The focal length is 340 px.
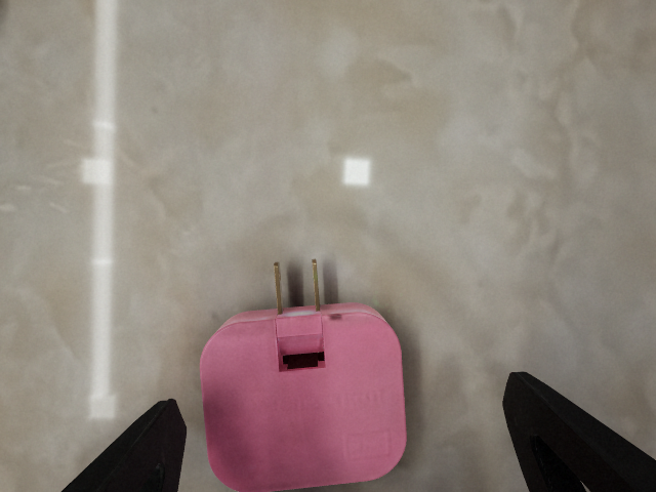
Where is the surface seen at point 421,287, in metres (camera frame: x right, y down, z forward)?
(0.035, 0.015, 0.128)

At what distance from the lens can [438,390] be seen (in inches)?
5.11

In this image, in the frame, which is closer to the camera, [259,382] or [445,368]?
[259,382]

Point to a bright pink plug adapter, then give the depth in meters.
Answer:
(253,393), 0.109 meters

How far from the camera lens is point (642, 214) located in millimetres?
131

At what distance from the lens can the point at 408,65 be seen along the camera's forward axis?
123 millimetres

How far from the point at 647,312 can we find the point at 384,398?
0.110 meters

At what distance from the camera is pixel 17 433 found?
12.2cm

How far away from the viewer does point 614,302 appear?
0.132 meters

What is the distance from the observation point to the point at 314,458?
0.364 ft

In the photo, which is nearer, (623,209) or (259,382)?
(259,382)

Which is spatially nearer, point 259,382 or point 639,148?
point 259,382

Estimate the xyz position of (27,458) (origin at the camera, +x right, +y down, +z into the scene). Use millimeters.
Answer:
(-108, 76, 123)

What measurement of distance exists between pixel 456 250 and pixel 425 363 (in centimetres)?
4.4

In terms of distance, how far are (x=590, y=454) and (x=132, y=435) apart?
9.7cm

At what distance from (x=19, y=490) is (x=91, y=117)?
136 millimetres

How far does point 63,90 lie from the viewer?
0.118 m

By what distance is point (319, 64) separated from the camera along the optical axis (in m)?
0.122
